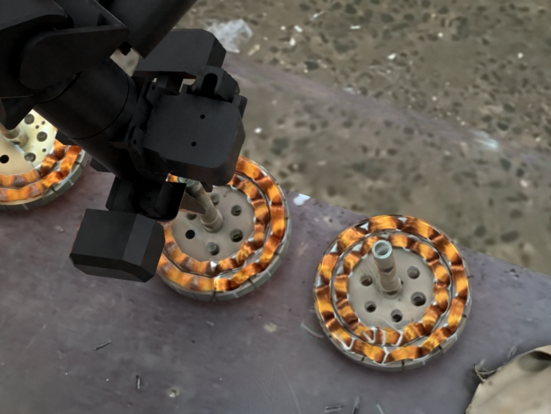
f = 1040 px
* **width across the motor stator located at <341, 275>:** 12.4 centimeters
